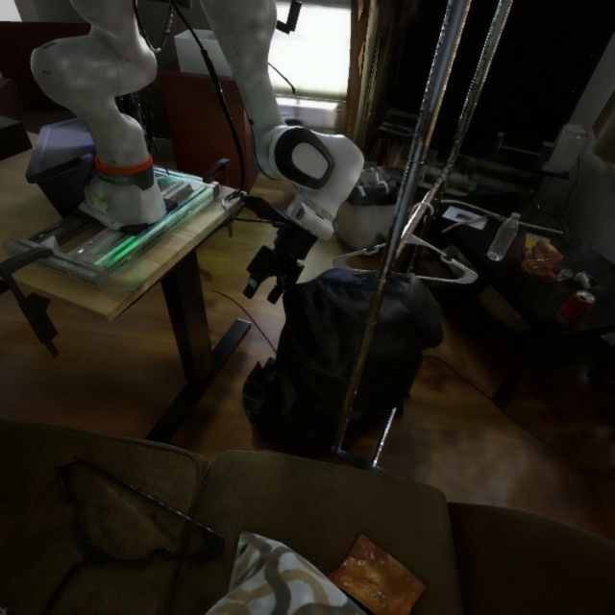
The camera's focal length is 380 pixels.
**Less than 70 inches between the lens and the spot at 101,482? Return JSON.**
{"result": true}

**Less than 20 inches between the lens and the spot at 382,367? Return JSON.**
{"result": false}

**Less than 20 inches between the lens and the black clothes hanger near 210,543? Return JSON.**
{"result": false}

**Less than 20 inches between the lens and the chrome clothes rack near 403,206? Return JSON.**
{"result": false}

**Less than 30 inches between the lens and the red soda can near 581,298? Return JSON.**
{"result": false}

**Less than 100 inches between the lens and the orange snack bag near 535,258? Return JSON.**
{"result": true}

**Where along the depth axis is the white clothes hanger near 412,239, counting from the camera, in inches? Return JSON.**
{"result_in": 40.2}

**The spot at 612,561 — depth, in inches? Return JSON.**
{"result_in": 30.6}

